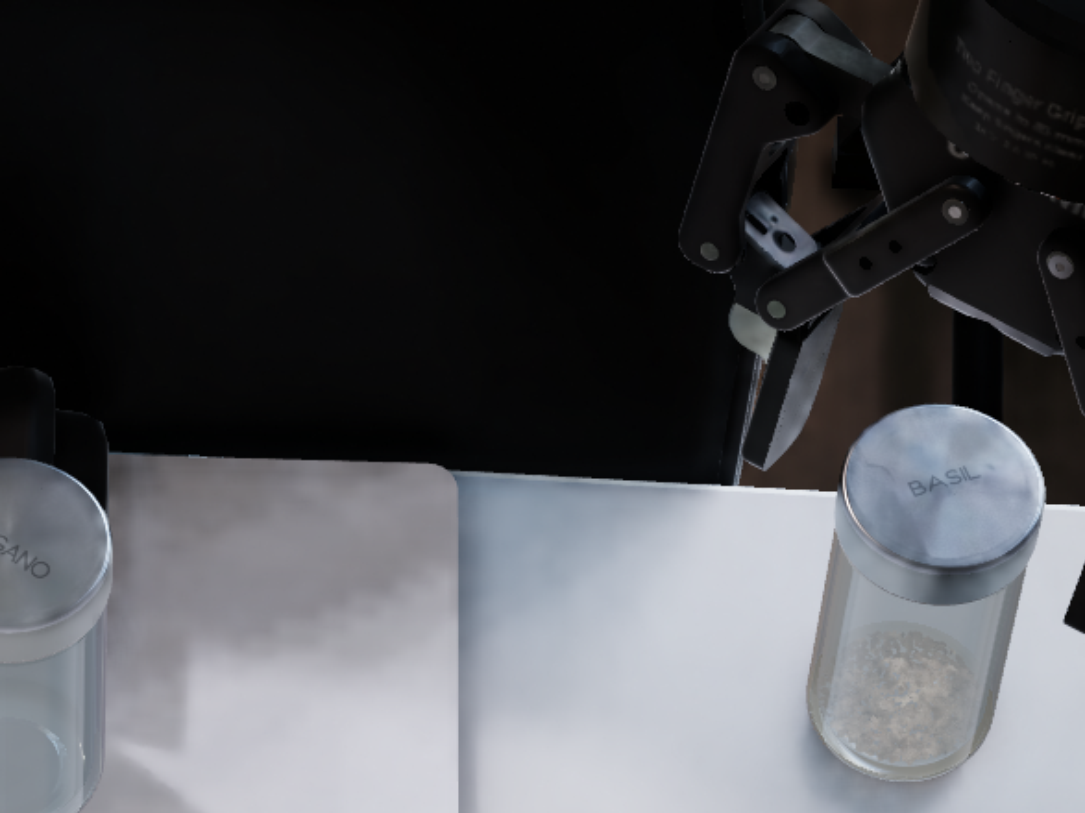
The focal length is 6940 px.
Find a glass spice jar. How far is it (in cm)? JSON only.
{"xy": [902, 684], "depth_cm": 152.6}
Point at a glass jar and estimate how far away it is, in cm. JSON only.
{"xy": [43, 771], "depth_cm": 151.5}
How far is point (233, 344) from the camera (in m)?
1.59
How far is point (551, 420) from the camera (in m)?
1.60
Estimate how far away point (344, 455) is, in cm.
160.7
